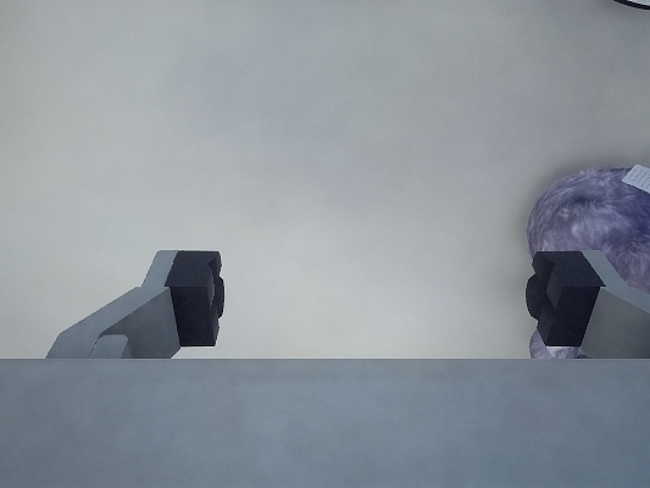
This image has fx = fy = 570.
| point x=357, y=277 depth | 19.8 in. |
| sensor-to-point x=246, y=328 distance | 21.3 in. |
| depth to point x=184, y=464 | 3.0 in. |
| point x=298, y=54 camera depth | 15.3 in. |
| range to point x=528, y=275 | 19.6 in. |
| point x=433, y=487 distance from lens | 2.9 in. |
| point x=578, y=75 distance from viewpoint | 15.5 in. |
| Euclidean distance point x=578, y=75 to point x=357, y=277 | 9.2 in. |
